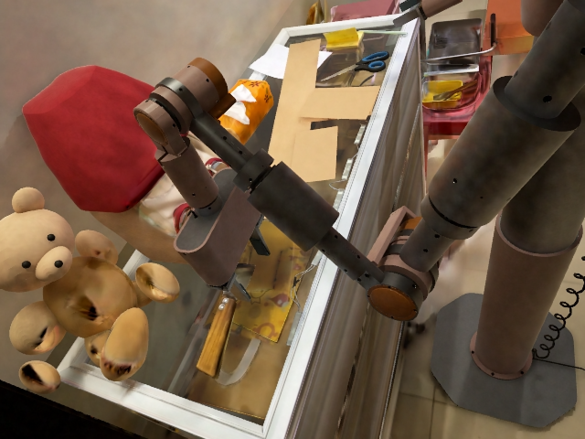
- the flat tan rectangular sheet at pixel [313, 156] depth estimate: 36.8 in
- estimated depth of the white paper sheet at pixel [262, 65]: 49.9 in
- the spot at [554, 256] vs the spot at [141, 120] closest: The spot at [141, 120]
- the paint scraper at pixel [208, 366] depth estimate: 25.7 in
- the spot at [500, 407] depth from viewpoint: 54.9 in
